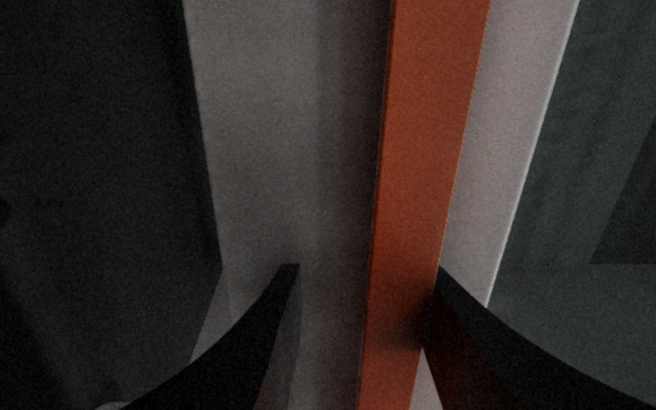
Is point (70,178) or is point (352,80) the farther one from the camera?
A) point (70,178)
B) point (352,80)
-> A
Give me the range from the camera to point (48,230).
A) 0.367 metres
B) 0.244 metres
-> A
Straight-line distance, point (92,130) to point (48,230)?
A) 0.131 metres
B) 0.184 metres
C) 0.093 metres
-> A
How far are point (27,396) and point (365,168) from each other?
A) 0.414 metres
B) 0.241 metres
-> A
